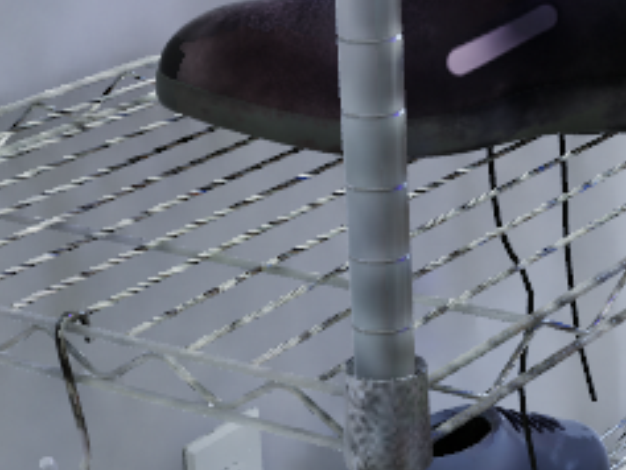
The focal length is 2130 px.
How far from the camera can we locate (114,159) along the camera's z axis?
4.084 feet

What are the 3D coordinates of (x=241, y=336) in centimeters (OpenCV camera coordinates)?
(-4.6, 6.5, 137.2)

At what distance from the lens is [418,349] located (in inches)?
61.13

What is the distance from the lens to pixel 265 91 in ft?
3.251

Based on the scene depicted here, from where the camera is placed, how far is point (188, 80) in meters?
1.007

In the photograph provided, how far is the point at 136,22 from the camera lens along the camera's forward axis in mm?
1243

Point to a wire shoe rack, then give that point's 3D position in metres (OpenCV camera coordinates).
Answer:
(365,59), at (0.017, -0.057, 0.691)

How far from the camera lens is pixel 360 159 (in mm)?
703

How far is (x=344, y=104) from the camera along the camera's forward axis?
0.702 m

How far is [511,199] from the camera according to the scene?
1632 mm

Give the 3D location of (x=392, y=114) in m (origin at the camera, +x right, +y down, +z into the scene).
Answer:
(0.026, -0.039, 0.700)
